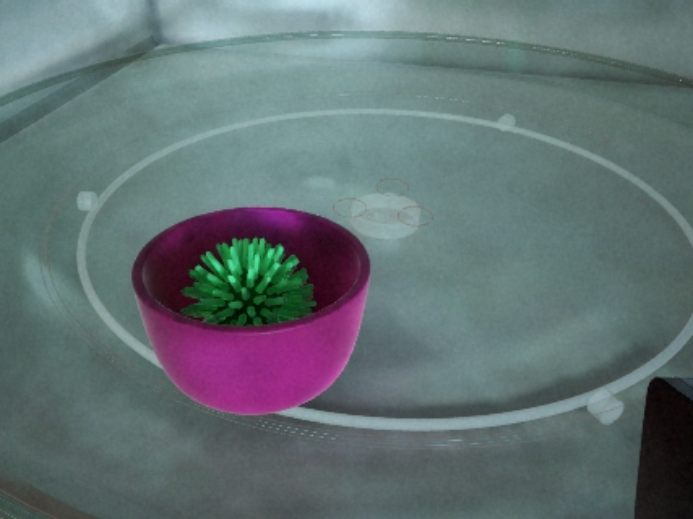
Q: Of pixel [172, 237] and pixel [675, 41], which is a longer way from the camera?
A: pixel [675, 41]
Q: How far does the camera sit from pixel [453, 13]? I need it in cm. No need to be exact. Spell it out.
A: forty-six centimetres
Q: From this vantage point, how far off is pixel [68, 7]? I need it in cm. No need to be exact. Spell it out.
A: forty-two centimetres
Q: Give me the depth of pixel [44, 13]. I need it in cm. No need to be exact. Spell it out.
A: forty centimetres
Q: What's the camera's distance to pixel [213, 352]? I need it in cm. No need to be exact. Spell it out.
A: seventeen centimetres
Q: distance camera pixel [104, 7]
I need it in cm. No need to be exact. Spell it out.
A: forty-five centimetres
Q: I want to know how far pixel [44, 13] is from pixel [172, 237]. I need it in cm. No need to be exact. Spell it out.
A: twenty-seven centimetres
